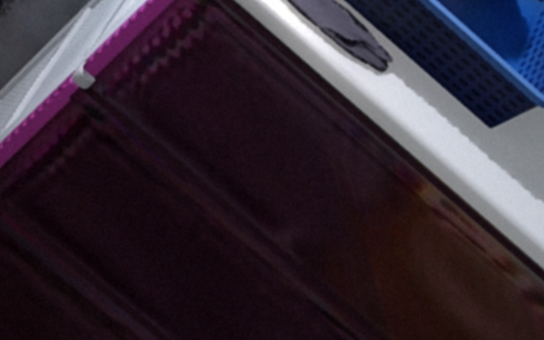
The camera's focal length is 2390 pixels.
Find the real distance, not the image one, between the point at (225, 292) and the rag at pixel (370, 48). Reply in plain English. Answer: Roughly 0.36 m.
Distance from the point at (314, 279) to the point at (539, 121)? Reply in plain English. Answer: About 0.30 m apart.
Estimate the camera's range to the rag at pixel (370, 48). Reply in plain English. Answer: 2.45 m or so.
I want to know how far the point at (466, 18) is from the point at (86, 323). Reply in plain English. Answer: Best guess: 0.56 m.
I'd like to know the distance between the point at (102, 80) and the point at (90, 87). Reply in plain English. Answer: It's about 0.02 m.
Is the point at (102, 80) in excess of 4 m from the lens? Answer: No.
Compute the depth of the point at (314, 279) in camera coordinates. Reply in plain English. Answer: 2.61 m from the camera.
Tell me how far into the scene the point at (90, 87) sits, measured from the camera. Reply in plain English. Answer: That's 2.55 m.
